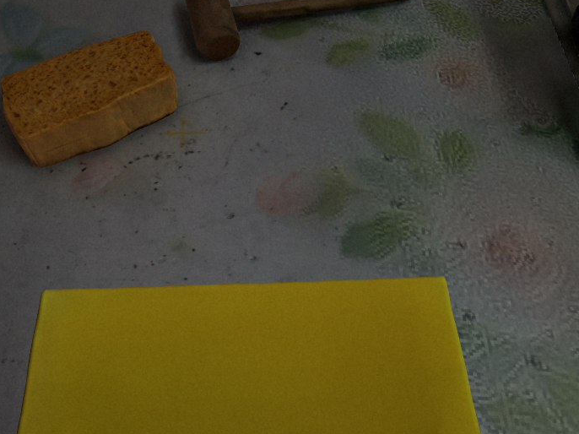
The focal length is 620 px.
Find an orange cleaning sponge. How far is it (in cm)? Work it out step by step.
Position in the image: (102, 110)
Edge pixels: (10, 127), (171, 69)
Size in pixels = √((171 - 10)² + (127 - 69)²) = 171 px
Physical size ≈ 11.1 cm
Distance from the camera = focal length · physical size / size in pixels = 620 · 11.1 / 171 = 40.2 cm
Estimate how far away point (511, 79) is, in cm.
45.8
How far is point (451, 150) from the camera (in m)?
0.422
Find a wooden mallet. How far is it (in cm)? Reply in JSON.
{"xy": [215, 17], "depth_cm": 45.2}
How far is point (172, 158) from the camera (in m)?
0.423
